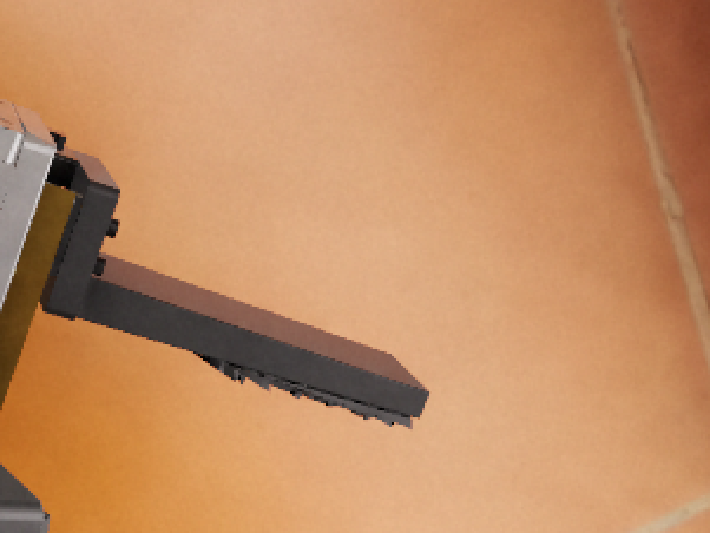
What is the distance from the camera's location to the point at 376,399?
289mm

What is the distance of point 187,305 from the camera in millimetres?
276

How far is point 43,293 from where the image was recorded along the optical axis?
0.267 m

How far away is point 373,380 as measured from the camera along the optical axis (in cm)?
28.8

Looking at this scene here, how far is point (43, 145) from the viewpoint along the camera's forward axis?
0.819ft

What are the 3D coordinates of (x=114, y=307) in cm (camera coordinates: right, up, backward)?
(-4.8, -0.8, -26.8)

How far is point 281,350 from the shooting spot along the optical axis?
28.0cm

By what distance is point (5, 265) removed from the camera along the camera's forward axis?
25.2 cm

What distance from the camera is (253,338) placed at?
0.278 m

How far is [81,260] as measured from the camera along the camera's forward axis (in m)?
0.259
